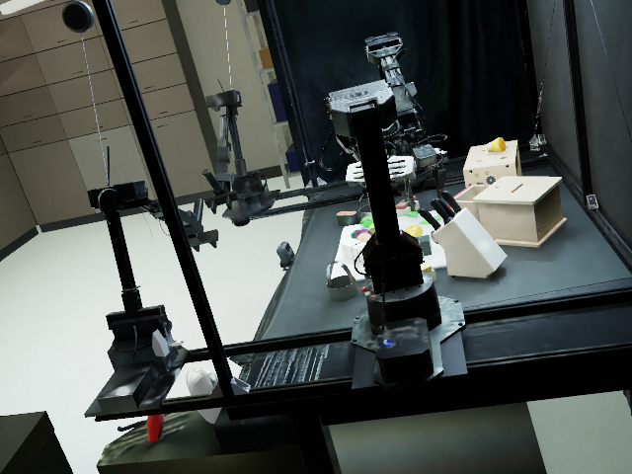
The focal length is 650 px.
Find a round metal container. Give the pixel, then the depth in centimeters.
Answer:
(345,285), 146.3 centimeters

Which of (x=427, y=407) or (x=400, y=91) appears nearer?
(x=427, y=407)

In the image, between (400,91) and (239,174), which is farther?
(239,174)

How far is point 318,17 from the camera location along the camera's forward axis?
2.032m

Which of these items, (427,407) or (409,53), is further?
(409,53)

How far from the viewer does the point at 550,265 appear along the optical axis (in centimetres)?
133.5

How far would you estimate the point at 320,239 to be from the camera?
1796 millimetres

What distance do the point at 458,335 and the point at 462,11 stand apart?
1.231 m

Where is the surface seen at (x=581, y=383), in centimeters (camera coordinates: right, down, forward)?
(43.8, 24.2, 107.1)

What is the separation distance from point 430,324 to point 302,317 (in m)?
0.342

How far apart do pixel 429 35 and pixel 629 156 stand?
3.299ft

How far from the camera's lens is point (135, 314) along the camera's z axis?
124.6 centimetres

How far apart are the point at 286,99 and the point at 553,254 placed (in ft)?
3.633

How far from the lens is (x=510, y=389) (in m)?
1.092

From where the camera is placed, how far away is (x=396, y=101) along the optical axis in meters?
1.644

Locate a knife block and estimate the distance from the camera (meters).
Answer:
(462, 248), 1.337 meters

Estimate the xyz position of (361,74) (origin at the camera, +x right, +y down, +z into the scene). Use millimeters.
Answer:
(152, -536, 2141)

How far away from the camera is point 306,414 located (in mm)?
1148

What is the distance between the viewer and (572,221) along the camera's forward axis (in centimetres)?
150.7
